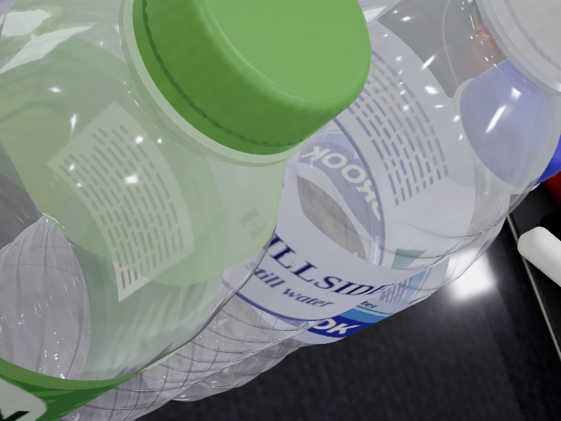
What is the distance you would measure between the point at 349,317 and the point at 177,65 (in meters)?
0.190

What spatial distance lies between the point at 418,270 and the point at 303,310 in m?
0.027

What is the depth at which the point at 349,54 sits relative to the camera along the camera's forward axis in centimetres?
15.1

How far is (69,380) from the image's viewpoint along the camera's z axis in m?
0.176

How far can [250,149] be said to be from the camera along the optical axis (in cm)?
14.9

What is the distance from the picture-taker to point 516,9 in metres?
0.189

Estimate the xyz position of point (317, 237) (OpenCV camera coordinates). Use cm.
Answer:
(0.7, 0.5, 21.7)

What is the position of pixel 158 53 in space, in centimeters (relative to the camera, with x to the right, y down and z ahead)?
(-1.5, -2.0, 14.3)

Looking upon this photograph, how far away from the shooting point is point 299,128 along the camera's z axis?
0.483ft

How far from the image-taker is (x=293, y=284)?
0.231 meters

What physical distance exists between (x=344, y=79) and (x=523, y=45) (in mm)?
54

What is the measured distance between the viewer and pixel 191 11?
0.138m

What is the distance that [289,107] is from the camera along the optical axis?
0.465 ft

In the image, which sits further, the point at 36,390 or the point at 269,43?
the point at 36,390

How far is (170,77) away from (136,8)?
11 mm

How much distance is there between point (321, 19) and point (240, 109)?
0.73 inches

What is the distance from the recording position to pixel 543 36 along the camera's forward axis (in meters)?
0.189

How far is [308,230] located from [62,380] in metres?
0.060

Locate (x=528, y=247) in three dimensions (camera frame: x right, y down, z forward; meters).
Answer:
(0.113, 0.017, 0.520)
